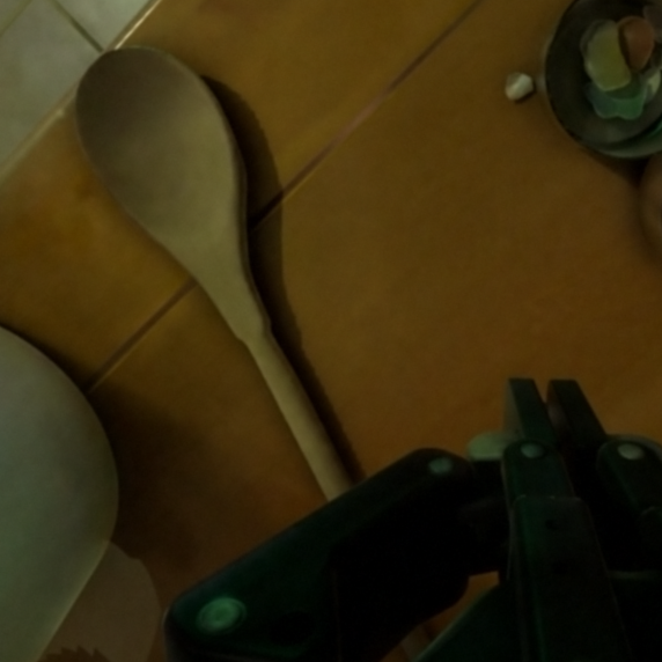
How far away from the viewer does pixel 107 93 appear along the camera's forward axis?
9.63 inches

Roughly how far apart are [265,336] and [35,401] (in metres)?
0.090

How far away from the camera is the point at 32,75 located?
113.6 cm

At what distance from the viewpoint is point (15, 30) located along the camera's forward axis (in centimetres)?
111.8

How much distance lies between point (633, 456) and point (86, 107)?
22.3cm

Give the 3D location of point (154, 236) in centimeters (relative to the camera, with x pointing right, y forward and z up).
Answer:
(-6.7, 25.9, 3.7)

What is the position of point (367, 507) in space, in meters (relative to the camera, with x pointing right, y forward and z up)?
(0.007, 0.106, -0.029)

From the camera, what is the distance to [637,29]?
213 mm

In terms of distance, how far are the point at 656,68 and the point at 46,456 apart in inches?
10.60

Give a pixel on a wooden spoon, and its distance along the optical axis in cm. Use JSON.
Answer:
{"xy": [195, 199], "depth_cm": 25.6}

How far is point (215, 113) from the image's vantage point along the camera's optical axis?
241 millimetres

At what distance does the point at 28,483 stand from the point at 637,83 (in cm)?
26.0

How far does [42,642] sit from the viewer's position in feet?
0.819

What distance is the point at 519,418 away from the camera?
0.458 feet

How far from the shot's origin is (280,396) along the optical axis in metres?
0.275
